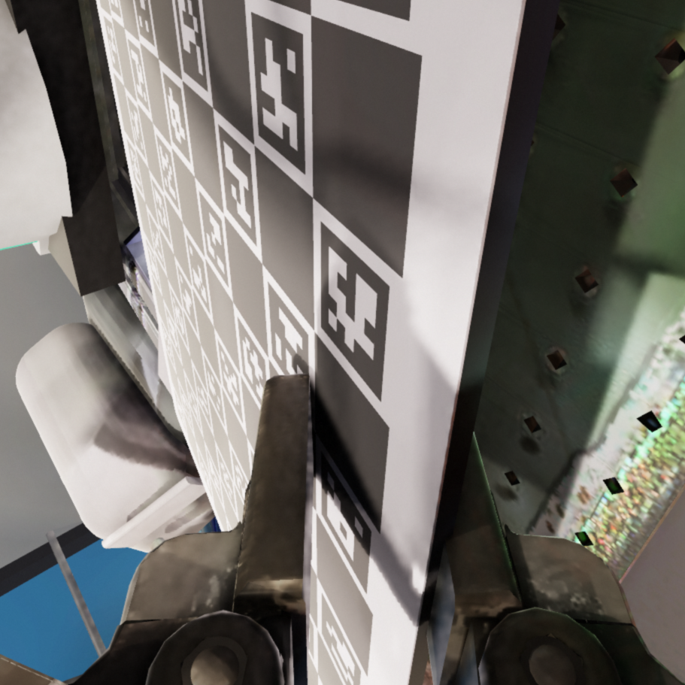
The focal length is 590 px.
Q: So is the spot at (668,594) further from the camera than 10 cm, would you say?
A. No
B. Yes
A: B. Yes
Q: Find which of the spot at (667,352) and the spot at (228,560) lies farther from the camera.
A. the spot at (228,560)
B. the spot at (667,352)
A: B. the spot at (667,352)
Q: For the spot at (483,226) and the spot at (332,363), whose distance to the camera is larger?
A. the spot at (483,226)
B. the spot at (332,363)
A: B. the spot at (332,363)
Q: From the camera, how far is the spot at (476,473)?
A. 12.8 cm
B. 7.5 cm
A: B. 7.5 cm
